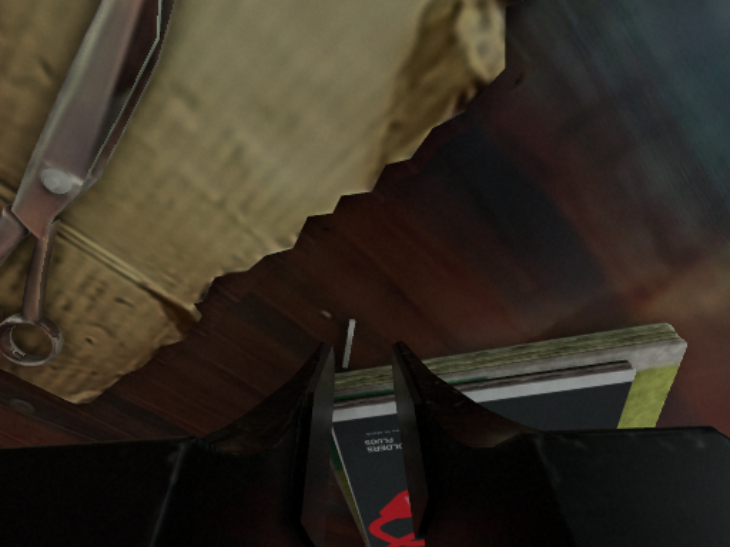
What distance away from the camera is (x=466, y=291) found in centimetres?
15.0

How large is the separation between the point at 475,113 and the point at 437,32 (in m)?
0.03

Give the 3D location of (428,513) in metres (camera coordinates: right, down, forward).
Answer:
(0.015, 0.058, 0.087)

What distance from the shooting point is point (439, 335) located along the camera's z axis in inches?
6.38

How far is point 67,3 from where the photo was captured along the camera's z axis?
0.311 feet

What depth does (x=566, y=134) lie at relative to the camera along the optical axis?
0.12 m

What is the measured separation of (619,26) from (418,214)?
0.08m

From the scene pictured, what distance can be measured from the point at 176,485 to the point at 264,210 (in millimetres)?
104

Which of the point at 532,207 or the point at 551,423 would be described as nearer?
the point at 532,207

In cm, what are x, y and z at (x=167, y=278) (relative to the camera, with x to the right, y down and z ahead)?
(-7.6, 0.2, 13.8)

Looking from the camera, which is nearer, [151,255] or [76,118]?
[76,118]

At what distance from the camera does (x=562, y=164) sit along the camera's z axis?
125 millimetres

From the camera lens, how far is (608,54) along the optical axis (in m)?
0.11

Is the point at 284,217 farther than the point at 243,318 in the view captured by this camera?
No

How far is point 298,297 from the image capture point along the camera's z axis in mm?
149

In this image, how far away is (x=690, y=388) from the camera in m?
0.18

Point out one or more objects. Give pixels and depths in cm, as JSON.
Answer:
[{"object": "silver scissors", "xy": [94, 114], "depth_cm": 10.3}, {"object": "green catalogue booklet", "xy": [662, 351], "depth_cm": 15.6}]

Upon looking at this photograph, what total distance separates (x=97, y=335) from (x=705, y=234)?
25.0cm
